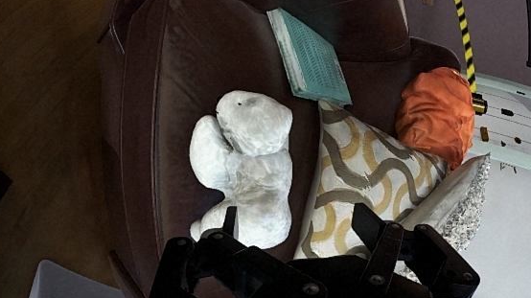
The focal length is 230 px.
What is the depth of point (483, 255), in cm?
67.0
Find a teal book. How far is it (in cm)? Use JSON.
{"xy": [301, 62], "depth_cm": 30.4}
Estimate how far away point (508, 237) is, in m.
0.630
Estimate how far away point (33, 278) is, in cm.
37.6
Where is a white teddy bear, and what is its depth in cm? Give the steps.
Pixel: (235, 147)
Opposite edges: (193, 169), (292, 169)
Size in pixels = 292 - 193 = 99 px
Actual size: about 9.3 cm
Distance from the camera = focal length * actual size / size in pixels = 230 * 9.3 / 99 = 21.6 cm
